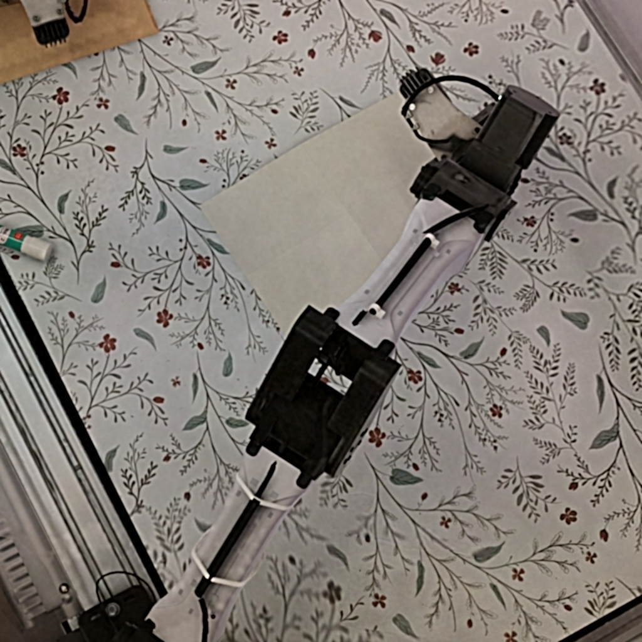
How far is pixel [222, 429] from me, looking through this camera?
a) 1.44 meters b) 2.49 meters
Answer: a
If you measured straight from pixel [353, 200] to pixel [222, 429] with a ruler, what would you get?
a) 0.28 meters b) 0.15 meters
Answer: a
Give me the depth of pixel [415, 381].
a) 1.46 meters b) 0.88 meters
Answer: a
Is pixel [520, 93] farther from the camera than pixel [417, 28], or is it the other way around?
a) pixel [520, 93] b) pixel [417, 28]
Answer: b
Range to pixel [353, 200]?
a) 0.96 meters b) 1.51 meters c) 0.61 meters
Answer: b
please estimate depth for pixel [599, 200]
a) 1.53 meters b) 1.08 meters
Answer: a
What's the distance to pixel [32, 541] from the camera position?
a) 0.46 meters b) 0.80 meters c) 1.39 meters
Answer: c
